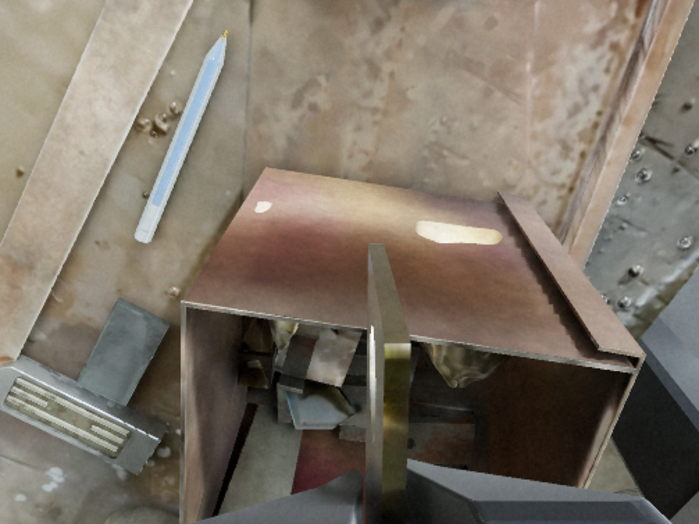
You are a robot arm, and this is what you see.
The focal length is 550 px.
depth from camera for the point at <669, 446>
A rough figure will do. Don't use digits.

Sixty-five centimetres

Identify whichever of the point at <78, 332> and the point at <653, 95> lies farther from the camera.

The point at <78, 332>

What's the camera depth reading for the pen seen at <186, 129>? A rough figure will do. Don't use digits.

Thirty centimetres

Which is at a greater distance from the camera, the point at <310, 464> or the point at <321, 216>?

The point at <310, 464>

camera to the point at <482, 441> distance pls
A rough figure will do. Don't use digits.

Thirty-three centimetres

